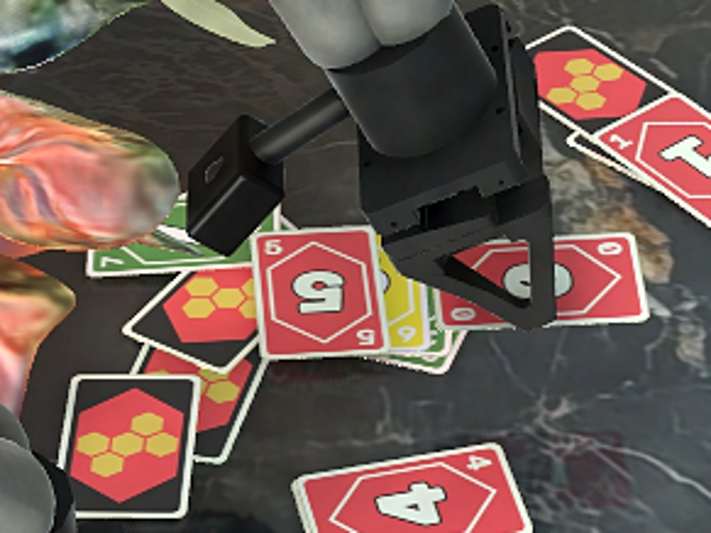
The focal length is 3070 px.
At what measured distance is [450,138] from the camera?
1.188m

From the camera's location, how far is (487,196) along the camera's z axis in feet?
3.912

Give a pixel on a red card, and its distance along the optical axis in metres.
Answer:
(612, 297), 1.264 metres

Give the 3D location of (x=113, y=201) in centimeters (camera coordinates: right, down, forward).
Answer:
(-8.2, -2.2, 103.9)

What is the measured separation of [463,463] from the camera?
4.141 ft

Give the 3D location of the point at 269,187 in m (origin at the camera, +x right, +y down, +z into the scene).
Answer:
(-0.034, -0.031, 1.211)

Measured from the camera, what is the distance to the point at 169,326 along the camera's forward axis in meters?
1.334

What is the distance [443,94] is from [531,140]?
4.5 cm

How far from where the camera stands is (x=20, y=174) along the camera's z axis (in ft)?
3.387

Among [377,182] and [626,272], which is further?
[626,272]

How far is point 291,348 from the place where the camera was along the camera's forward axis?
1.314 meters

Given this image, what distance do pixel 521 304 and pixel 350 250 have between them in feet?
0.473

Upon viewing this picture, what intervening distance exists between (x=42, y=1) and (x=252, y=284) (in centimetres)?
26.7

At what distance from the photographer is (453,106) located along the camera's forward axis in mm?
1182

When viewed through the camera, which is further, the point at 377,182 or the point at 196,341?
the point at 196,341

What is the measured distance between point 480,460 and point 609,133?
228 mm

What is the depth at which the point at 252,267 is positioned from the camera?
1356mm
